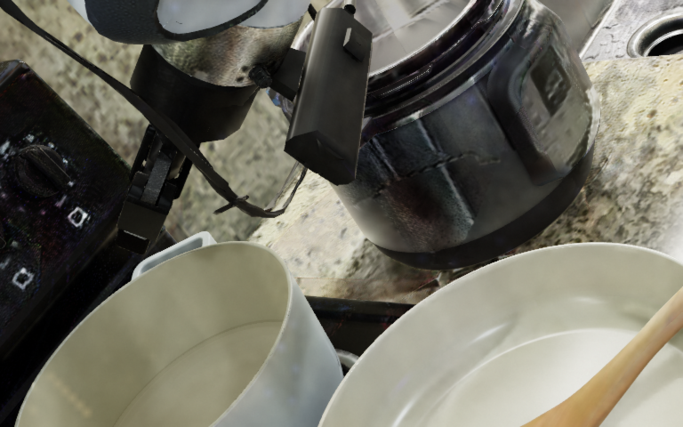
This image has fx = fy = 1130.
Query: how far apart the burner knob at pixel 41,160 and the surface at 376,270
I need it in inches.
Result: 13.4 in
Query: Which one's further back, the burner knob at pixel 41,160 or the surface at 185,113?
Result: the burner knob at pixel 41,160
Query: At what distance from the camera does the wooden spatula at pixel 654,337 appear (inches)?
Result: 26.8 in
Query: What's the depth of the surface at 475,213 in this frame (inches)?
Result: 38.0 in
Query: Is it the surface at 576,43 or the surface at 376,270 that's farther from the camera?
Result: the surface at 576,43
